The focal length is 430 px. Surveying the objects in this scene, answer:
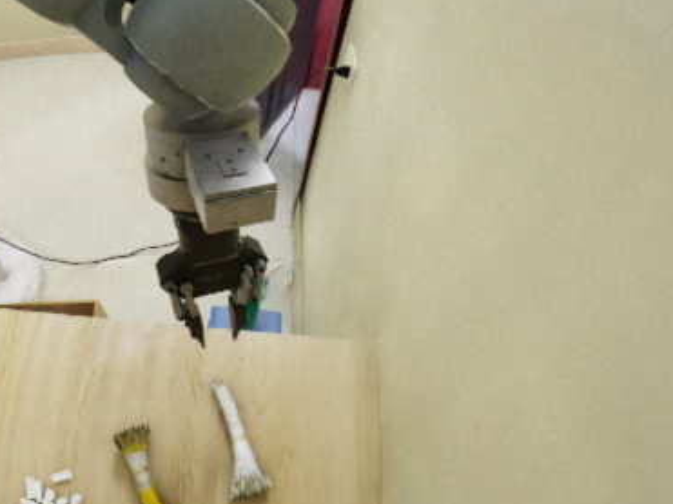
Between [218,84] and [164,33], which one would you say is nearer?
[164,33]

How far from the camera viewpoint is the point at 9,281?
1.150 metres

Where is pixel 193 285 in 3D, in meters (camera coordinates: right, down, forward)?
(-0.117, 0.026, 0.336)

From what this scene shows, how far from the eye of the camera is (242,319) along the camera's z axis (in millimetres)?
398

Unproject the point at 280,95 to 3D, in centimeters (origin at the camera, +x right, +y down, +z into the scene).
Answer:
(-23.8, -73.0, 188.5)

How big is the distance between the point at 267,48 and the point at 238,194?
0.080 meters

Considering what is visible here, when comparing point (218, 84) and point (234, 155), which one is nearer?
point (218, 84)

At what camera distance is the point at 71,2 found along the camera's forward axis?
0.172 meters

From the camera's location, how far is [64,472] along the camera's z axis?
372mm

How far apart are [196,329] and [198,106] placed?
0.738 feet

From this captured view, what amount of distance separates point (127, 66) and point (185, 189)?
0.281 ft

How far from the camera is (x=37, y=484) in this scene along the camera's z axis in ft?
1.152

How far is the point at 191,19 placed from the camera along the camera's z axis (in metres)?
0.179

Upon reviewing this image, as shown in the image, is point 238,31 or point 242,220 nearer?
point 238,31

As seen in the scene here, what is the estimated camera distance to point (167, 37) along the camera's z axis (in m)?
0.182

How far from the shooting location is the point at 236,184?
20.8 centimetres

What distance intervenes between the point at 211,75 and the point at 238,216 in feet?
0.247

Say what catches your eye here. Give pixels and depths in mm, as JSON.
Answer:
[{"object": "standing fan", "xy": [8, 265], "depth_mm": 1181}]
